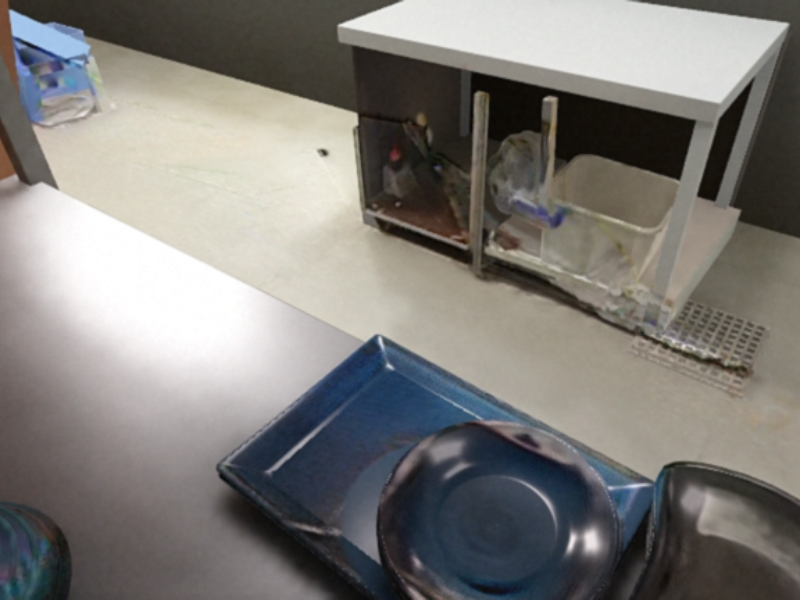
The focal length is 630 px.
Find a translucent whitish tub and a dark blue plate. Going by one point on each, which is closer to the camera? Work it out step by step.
Translucent whitish tub: pixel (606, 199), depth ≈ 179.2 cm
Dark blue plate: pixel (443, 493), depth ≈ 45.3 cm
Compare the depths: 45.3 < 179.2
Answer: dark blue plate
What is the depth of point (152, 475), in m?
0.528
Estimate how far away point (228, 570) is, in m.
0.462
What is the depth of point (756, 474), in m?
1.317
